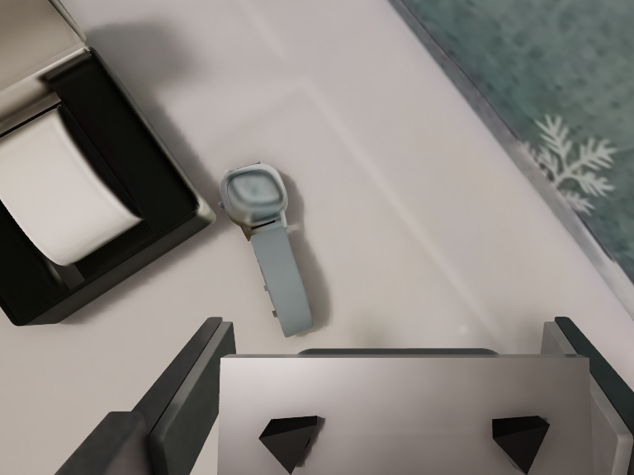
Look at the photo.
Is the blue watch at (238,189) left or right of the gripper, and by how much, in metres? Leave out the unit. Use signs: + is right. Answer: -0.080
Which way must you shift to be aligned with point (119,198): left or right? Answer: left
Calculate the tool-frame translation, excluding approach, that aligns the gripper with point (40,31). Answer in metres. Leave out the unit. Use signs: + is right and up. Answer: -0.172, 0.095
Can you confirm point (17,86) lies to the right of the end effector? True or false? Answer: false
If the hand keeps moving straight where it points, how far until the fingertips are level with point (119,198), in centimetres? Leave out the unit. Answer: 10.8
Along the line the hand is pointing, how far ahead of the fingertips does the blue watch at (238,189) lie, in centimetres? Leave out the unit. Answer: 13.7
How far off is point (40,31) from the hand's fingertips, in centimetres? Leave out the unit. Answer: 24.1
